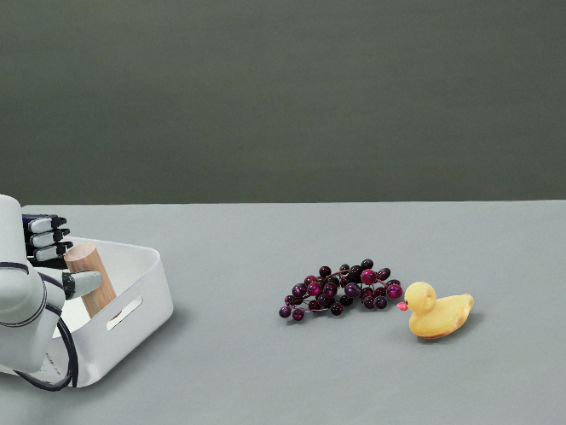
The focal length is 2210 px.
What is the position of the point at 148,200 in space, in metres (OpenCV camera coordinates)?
(-0.217, -0.019, 3.567)

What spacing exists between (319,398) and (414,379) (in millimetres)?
123

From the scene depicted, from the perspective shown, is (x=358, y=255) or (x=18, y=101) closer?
(x=358, y=255)

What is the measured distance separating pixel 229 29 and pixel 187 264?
38.0 cm

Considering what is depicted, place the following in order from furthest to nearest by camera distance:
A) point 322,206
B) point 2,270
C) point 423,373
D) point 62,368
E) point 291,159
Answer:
point 291,159, point 322,206, point 62,368, point 423,373, point 2,270

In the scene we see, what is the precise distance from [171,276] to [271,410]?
455mm

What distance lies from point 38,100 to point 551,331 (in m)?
1.20

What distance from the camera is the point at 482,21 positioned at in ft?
10.02

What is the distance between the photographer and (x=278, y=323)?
2900mm

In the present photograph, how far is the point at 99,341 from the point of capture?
2905 millimetres

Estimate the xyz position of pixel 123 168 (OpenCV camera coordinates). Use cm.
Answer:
(-25.7, -7.1, 355.3)

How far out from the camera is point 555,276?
276.4 centimetres

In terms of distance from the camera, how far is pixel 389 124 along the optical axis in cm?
323.7

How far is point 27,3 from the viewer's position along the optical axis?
11.314ft

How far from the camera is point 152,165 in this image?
3.52 metres

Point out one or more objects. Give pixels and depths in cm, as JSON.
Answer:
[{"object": "yellow rubber duck", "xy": [441, 324], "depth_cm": 271.3}]

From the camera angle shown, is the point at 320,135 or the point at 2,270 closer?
the point at 2,270

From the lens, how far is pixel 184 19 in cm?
331.2
